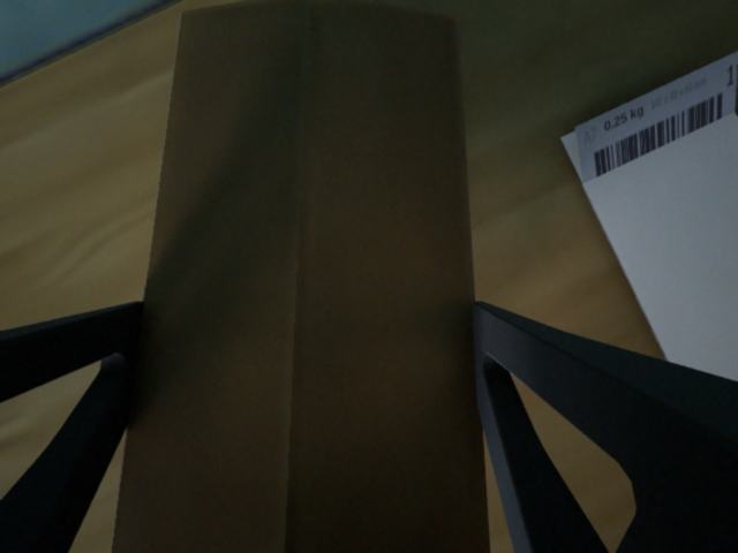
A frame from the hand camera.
Which of these two is further from the camera: pixel (261, 335), pixel (371, 47)? Use a full sentence. Measured from the camera, the farther of pixel (261, 335) and pixel (371, 47) is pixel (371, 47).
what's the real distance the white printed shipping label at pixel (676, 98) to pixel (467, 196)
Use a full sentence. The 3D distance between the white printed shipping label at pixel (676, 98) and pixel (467, 196) comes to 12.7 cm.
Quick one: pixel (603, 188) or pixel (174, 332), which is farther out from the camera? Use a full sentence. Of pixel (174, 332) and pixel (603, 188), the more remote from the camera is pixel (603, 188).
Kindly provide the distance between pixel (261, 335) and pixel (174, 332). Use a full sentence. In the real scene, pixel (261, 335) and pixel (174, 332) are separated by 2.4 cm, point to point.
Need the camera-distance difference: the white printed shipping label at pixel (676, 98) minus pixel (467, 196). Use a full sentence. The range offset of the white printed shipping label at pixel (676, 98) beyond pixel (467, 196) is 5.5 cm.
the depth at pixel (127, 389)? Use a full sentence. The estimated depth of pixel (127, 389) from the camera is 9.0 cm.
